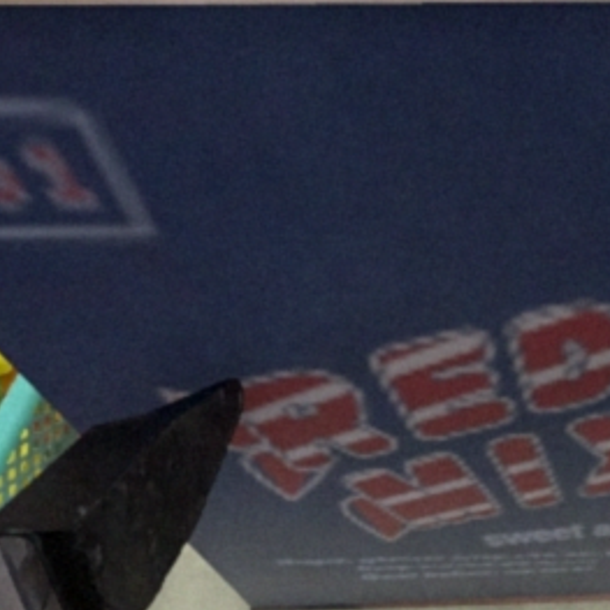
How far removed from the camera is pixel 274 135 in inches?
3.67

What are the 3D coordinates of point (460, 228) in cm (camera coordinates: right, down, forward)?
(2.9, -1.3, 9.8)

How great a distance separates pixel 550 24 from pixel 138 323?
3.77 inches

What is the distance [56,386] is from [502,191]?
0.114 meters

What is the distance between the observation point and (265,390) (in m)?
0.140

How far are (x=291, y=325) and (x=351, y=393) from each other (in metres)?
0.026

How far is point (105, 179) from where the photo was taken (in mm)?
104

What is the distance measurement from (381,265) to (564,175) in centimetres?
3.7

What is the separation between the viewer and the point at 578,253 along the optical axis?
0.318ft

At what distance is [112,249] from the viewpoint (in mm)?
115

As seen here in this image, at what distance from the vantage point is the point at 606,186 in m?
0.087

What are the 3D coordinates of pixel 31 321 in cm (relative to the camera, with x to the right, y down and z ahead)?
(-5.3, 0.6, 13.3)

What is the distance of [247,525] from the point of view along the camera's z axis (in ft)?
0.656

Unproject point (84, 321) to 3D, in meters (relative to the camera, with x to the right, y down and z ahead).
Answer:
(-0.043, 0.005, 0.130)

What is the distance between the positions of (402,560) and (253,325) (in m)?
0.146

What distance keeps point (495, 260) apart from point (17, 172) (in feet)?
0.264

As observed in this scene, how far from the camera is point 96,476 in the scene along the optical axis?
8.0 centimetres

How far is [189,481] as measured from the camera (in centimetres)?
9.7
